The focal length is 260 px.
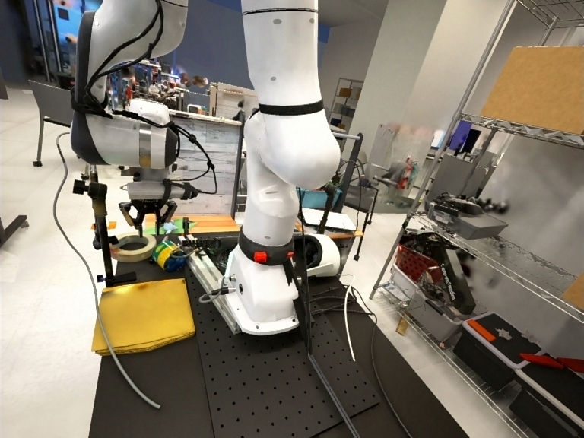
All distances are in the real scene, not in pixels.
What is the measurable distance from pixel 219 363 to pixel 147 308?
201mm

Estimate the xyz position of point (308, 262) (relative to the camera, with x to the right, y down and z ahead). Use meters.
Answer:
(0.054, 0.143, 0.847)

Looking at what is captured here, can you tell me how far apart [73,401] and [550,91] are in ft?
7.404

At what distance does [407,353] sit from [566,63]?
5.105 ft

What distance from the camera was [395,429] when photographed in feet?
1.530

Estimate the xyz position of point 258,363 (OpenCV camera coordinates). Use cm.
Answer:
(-6.5, 28.3, 50.6)

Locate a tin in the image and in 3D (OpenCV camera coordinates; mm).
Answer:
[162,255], at (-330, 94, 659)

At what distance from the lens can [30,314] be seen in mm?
1250

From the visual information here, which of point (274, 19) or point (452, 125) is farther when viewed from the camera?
point (452, 125)

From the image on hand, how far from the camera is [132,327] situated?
1.669 ft

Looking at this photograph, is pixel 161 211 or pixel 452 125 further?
pixel 452 125

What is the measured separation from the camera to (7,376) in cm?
101.3

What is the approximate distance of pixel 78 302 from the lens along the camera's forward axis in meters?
1.364

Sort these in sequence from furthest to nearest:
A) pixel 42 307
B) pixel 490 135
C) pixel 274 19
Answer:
pixel 490 135 → pixel 42 307 → pixel 274 19

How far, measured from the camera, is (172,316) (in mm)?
549

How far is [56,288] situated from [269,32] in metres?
1.755

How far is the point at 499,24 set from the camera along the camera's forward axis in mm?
1166

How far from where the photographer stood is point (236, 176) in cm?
123.5
